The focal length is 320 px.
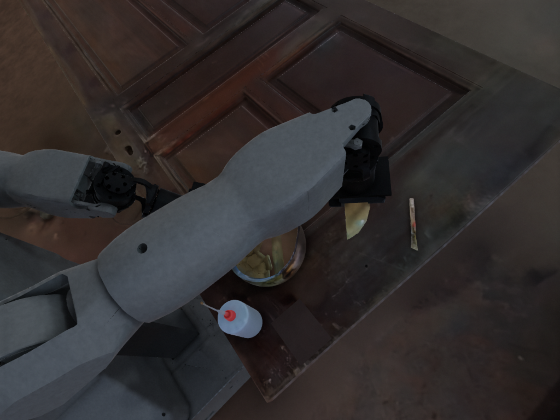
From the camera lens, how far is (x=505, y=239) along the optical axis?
4.135 ft

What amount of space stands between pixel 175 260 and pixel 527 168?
2.129 feet

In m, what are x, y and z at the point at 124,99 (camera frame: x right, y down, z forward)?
(-0.475, -0.338, 0.978)

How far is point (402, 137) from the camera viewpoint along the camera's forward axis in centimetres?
70.5

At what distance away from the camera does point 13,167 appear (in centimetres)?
52.2

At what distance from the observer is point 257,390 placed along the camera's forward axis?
1.22m

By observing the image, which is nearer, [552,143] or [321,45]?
[552,143]

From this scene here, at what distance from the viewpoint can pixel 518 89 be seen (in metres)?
0.68

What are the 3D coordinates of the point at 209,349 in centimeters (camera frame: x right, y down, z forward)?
(-23.9, 47.0, 107.7)

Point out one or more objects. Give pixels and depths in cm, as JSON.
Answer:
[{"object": "long thin utensil", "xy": [412, 217], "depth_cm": 60.6}, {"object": "white glue bottle", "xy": [250, 324], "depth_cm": 52.7}]

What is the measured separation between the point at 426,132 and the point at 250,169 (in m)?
0.51

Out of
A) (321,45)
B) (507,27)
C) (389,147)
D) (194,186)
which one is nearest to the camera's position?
(194,186)

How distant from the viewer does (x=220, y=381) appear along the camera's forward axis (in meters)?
1.02

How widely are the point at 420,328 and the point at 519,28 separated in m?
1.68

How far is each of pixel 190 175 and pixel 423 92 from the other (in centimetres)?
58.7

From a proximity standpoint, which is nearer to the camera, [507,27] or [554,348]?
[554,348]

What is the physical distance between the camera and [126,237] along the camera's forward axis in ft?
1.06

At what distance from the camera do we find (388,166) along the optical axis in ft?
1.61
